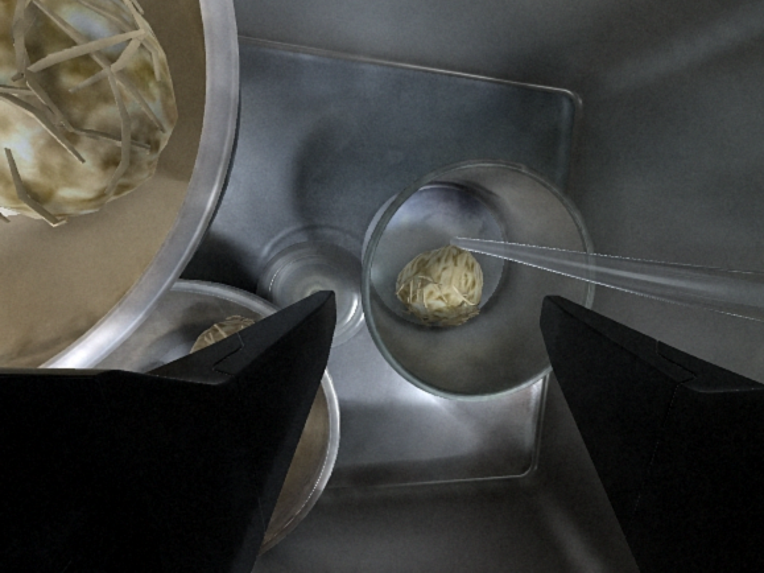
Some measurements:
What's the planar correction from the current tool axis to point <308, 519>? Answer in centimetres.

Left by 11.3 centimetres, then down by 31.1 centimetres.

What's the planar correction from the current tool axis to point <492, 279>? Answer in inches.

Right by 2.8 inches, then down by 4.4 inches.

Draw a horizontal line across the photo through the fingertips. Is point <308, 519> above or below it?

Below.

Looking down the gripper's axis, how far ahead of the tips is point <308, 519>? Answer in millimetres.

Around 148 millimetres.

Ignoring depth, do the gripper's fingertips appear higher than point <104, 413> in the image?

Yes.

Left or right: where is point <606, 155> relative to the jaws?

Right.

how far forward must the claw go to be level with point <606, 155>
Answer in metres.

Around 0.266 metres.

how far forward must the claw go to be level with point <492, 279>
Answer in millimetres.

Around 264 millimetres.

